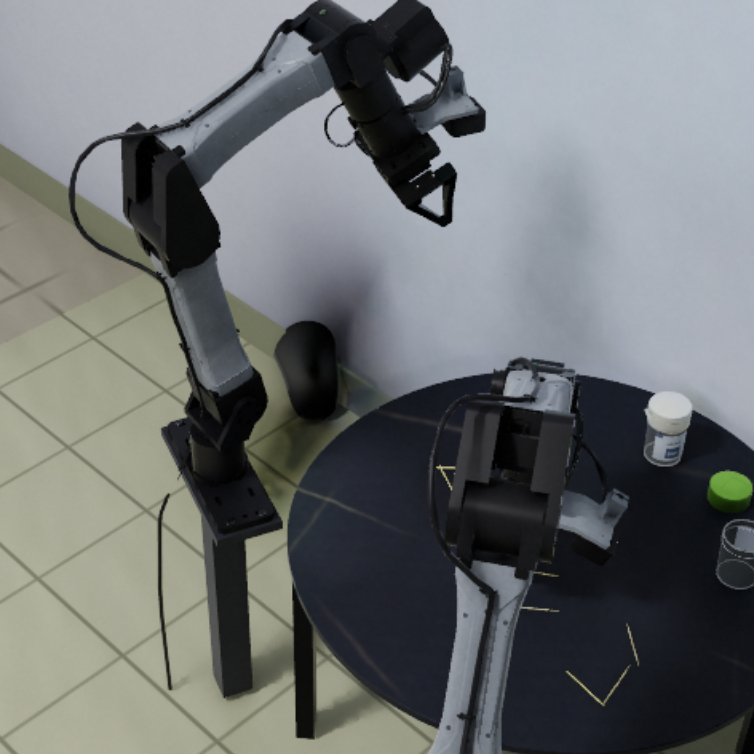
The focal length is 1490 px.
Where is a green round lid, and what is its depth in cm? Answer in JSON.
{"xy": [737, 492], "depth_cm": 172.4}
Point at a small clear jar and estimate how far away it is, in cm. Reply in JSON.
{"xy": [663, 448], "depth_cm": 177.1}
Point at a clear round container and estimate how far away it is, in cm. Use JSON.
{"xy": [738, 542], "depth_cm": 165.6}
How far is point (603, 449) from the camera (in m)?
1.816
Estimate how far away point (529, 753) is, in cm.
148.4
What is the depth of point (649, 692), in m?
1.533
